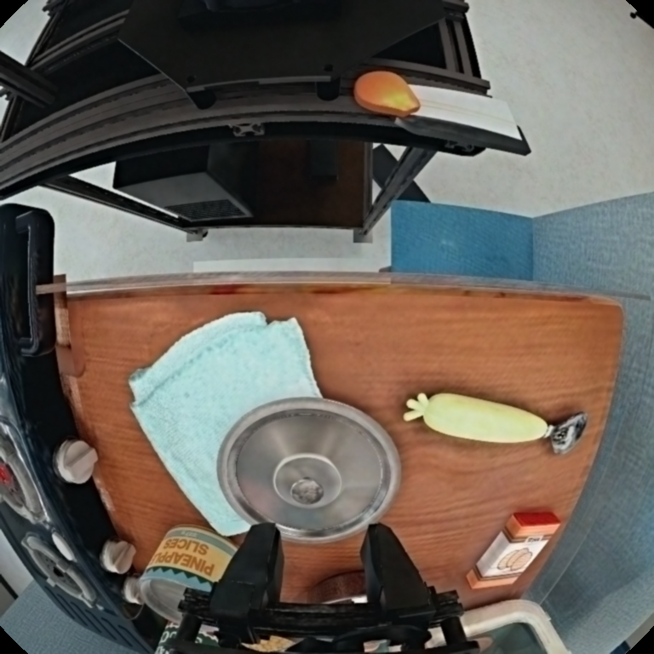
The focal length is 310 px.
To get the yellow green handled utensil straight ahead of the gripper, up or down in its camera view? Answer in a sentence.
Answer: That's a move up.
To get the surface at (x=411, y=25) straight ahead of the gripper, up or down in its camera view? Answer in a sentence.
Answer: That's a move up.
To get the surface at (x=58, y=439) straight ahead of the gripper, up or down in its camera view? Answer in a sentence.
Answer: That's a move up.
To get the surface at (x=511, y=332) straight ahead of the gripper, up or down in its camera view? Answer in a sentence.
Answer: That's a move up.
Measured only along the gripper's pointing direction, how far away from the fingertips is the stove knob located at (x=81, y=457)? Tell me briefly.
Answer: About 1.1 in along the axis.
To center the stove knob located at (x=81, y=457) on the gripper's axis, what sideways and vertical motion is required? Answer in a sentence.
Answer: Move 6.2 in to the left and 0.3 in up.
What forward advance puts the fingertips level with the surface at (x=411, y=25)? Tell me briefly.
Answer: Looks like 0.8 in.
